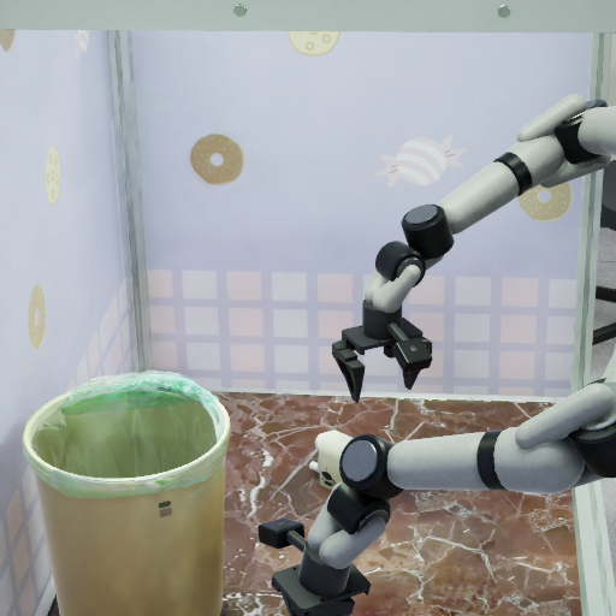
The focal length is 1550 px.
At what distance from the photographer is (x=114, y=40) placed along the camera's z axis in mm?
2438

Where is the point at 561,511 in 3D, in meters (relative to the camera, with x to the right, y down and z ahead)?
(0.370, 0.298, 2.262)

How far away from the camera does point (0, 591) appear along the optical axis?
1945mm

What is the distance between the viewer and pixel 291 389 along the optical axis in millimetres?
2701

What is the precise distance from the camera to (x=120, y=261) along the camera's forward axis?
2581 mm

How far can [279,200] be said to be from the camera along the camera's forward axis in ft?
8.40

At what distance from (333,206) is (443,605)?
76.3cm

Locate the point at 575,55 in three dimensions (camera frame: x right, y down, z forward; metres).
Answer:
(0.415, -0.391, 2.406)

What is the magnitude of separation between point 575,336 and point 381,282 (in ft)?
1.68

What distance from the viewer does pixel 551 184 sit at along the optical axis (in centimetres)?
226.0

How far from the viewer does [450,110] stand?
246.7 centimetres

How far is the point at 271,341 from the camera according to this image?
2.67 metres

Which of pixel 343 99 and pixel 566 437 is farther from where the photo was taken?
pixel 343 99

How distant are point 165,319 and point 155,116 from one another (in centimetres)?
36.5

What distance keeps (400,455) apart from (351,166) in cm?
92.4

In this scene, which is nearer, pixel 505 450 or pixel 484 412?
pixel 505 450
